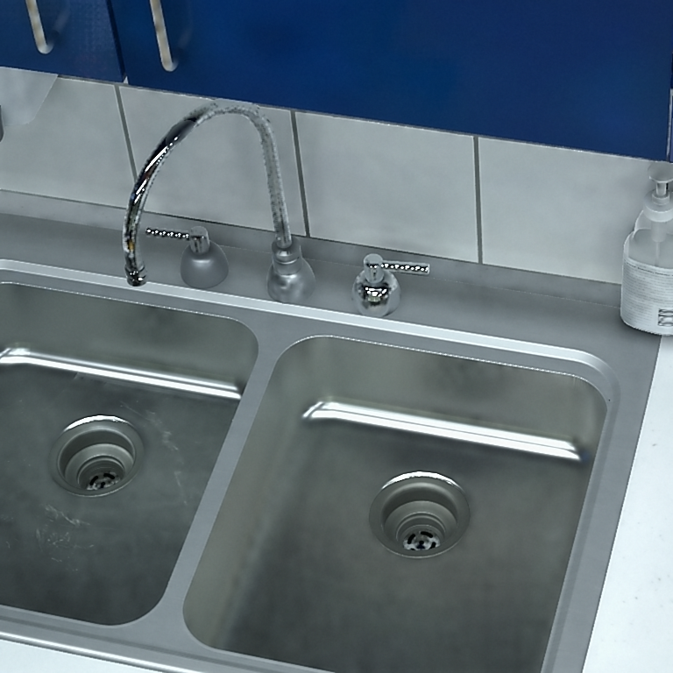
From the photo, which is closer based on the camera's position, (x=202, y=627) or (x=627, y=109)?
(x=627, y=109)

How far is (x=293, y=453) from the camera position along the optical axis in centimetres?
238.7

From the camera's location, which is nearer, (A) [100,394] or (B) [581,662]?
(B) [581,662]

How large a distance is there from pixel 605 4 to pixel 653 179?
1.925 feet

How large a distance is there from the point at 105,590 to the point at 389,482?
0.34 meters

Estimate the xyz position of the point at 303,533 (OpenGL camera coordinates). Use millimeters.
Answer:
(-36, -215, -2321)

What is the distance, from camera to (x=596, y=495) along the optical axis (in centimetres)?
216.6

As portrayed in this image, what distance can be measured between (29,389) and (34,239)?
17.6 centimetres

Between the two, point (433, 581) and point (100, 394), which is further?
point (100, 394)

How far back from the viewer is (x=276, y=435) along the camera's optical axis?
7.761 feet

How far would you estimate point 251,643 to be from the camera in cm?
223.2

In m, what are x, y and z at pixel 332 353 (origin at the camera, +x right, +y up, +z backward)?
(-0.004, -0.019, -2.365)

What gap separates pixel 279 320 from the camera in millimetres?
2365

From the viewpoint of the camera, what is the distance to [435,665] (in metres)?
2.20

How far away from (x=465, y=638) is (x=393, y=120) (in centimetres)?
70.0

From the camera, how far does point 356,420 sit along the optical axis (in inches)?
94.99

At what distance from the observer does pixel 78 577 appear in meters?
2.31
